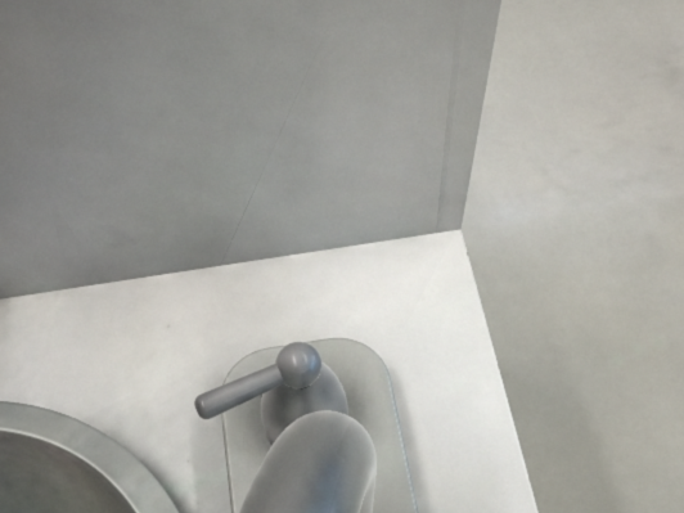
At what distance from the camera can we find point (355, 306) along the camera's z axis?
0.349m

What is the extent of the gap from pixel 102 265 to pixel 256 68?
113 mm

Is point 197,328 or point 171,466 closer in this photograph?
point 171,466

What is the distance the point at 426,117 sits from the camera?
30.3 centimetres

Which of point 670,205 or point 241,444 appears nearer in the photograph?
point 241,444

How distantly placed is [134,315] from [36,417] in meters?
0.054

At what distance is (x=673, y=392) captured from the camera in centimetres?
81.3

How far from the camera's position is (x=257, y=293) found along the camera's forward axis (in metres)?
0.353

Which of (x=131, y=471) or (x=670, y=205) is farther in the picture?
(x=670, y=205)

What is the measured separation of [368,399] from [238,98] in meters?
0.108

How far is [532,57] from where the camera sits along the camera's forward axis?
102.0 centimetres

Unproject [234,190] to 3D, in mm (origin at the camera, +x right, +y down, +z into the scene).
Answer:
(-36, -22, 320)

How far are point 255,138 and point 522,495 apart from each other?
0.146 meters

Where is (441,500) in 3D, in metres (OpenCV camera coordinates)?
(0.033, 0.081, 0.311)

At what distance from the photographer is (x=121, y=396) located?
1.090ft

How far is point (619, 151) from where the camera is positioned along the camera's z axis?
0.952 metres

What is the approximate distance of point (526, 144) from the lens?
958mm
